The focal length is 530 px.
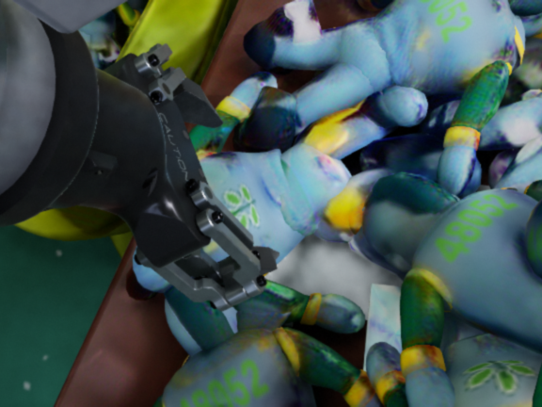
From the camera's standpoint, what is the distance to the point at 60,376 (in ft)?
3.223

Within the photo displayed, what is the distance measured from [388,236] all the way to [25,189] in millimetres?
261

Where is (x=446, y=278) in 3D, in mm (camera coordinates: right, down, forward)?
(102, 43, 304)

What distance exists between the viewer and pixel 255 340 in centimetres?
34.0

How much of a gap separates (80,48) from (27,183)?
1.55 inches

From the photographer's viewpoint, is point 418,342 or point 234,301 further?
point 418,342

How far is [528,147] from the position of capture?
0.380 meters

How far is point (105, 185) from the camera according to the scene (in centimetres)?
17.7

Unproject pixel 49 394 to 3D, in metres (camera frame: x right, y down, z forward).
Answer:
(-0.408, 0.351, 0.973)

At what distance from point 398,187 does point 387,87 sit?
83mm

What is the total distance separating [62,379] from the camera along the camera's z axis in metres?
0.981

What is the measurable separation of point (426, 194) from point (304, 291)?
0.121 metres

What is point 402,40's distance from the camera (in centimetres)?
36.8

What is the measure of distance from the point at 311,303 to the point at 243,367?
72 mm

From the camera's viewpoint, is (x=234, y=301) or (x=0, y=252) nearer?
(x=234, y=301)

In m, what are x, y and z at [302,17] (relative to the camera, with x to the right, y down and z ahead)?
(0.024, -0.142, 0.400)

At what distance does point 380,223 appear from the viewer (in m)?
0.360

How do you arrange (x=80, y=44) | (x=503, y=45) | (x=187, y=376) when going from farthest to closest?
(x=503, y=45), (x=187, y=376), (x=80, y=44)

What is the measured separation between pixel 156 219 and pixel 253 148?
0.199m

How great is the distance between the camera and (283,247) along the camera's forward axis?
14.48 inches

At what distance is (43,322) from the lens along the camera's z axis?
1.007m

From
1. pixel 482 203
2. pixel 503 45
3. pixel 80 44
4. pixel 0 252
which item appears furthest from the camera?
pixel 0 252

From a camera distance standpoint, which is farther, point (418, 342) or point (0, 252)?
point (0, 252)
